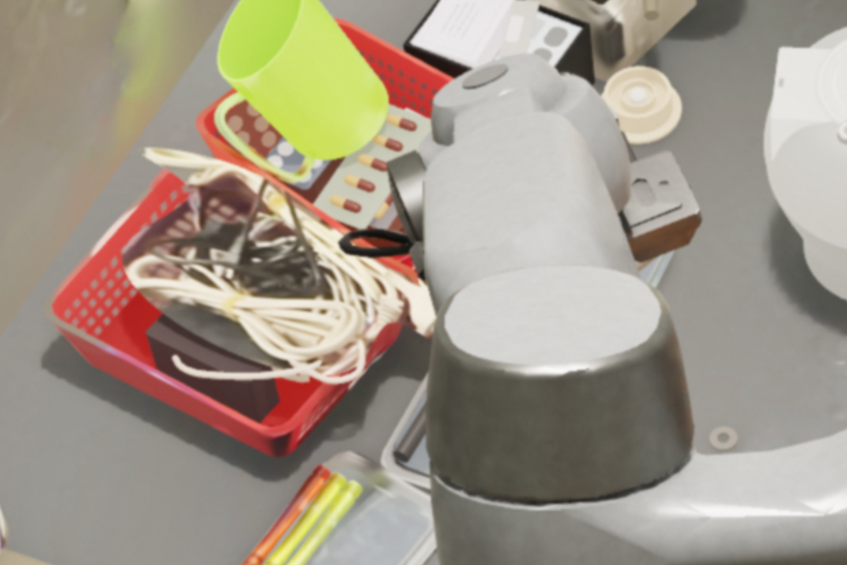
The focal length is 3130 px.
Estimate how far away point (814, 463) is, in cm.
106.3
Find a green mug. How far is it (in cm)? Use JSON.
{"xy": [293, 94], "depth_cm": 183.3}
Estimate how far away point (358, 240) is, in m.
1.83
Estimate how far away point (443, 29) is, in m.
1.90
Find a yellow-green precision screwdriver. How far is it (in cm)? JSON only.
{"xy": [332, 493], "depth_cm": 177.6}
